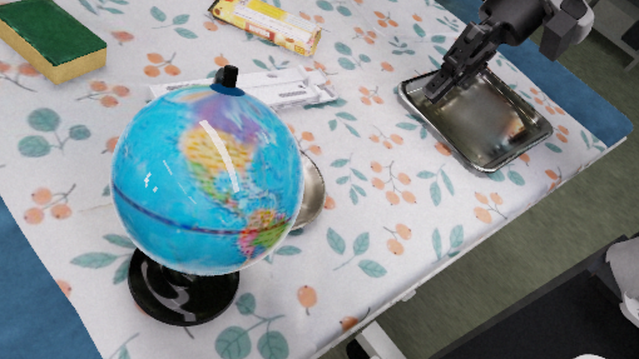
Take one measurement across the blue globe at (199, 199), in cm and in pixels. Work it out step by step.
Real span ~ 12.8 cm
Endpoints: (130, 120), (255, 263)
Span in pixels = sqrt((255 - 130)**2 + (263 - 120)**2) = 190 px
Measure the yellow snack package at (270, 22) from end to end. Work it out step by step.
Real span ~ 18.1 cm
Endpoints: (215, 0), (319, 43)
Span in pixels = sqrt((319 - 215)**2 + (43 - 0)**2) = 113 px
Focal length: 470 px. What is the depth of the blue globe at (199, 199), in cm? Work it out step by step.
Distance from the camera = focal length * real span / span in pixels = 470 * 12.8 / 190 = 31.7 cm
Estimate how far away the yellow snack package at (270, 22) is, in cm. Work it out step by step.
Distance from the camera = focal length * real span / span in pixels = 470 * 18.1 / 113 = 75.3 cm
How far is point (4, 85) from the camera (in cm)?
53.8
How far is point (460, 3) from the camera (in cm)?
109.3
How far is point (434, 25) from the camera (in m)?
0.98
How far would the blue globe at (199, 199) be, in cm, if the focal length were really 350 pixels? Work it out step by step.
Distance from the camera = focal length * real span / span in pixels = 350 * 12.8 / 190 = 23.6 cm
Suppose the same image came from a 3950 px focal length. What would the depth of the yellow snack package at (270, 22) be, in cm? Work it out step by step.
Distance from the camera = focal length * real span / span in pixels = 3950 * 18.1 / 113 = 632.7 cm
